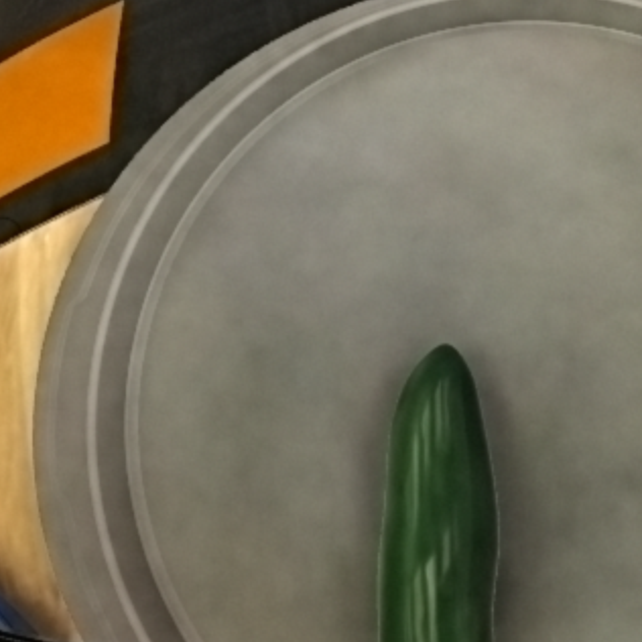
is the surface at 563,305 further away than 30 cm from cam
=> No
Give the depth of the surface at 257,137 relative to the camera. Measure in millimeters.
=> 201 mm
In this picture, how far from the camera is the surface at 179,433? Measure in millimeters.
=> 172 mm
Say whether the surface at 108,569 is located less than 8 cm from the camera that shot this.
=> No
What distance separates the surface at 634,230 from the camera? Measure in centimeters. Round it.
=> 16 cm
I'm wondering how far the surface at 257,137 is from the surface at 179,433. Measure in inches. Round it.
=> 4 in
